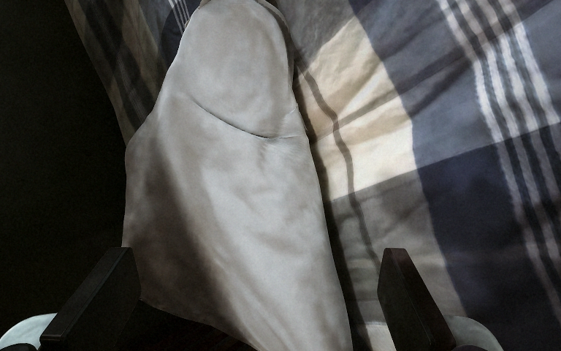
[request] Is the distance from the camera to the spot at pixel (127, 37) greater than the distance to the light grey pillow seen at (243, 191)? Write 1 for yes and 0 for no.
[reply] 1
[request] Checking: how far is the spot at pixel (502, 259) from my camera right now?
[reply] about 22.6 centimeters
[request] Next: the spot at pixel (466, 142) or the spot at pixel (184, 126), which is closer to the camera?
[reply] the spot at pixel (466, 142)
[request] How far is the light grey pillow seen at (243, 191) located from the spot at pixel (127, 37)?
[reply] about 48.6 centimeters
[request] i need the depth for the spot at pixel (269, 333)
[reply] about 36.9 centimeters
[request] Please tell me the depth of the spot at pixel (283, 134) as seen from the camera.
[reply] about 34.8 centimeters
